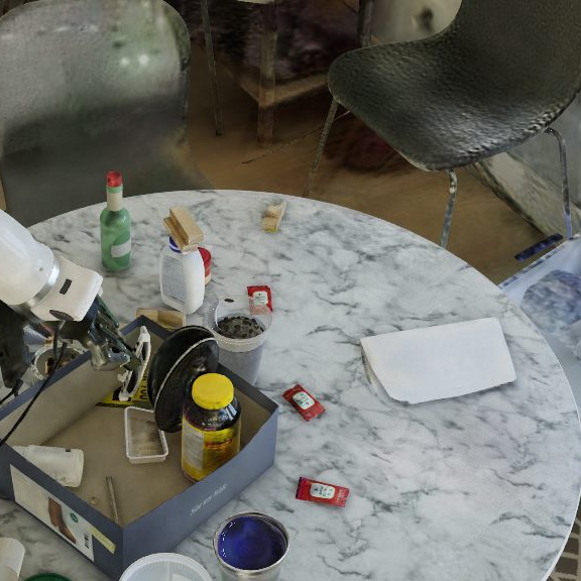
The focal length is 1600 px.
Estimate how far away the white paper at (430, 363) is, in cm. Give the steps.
Real size ≈ 22.8 cm
Edges: (365, 374), (508, 351)
Apparent size = √((508 - 365)² + (374 - 351)²) = 145 px
Distance = focal length · real size / apparent size = 1600 · 22.8 / 145 = 251.6 cm
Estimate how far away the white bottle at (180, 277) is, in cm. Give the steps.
Real size ≈ 7.2 cm
Edges: (159, 277), (204, 277)
Apparent size = 204 - 159 = 45 px
Distance = focal length · real size / apparent size = 1600 · 7.2 / 45 = 256.0 cm
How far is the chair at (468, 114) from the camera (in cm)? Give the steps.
Real size ≈ 50.2 cm
Edges: (329, 91), (554, 129)
Apparent size = √((554 - 329)² + (129 - 91)²) = 228 px
Distance = focal length · real size / apparent size = 1600 · 50.2 / 228 = 352.3 cm
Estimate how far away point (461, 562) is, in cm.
215.0
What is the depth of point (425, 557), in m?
2.15
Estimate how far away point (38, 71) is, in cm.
311.7
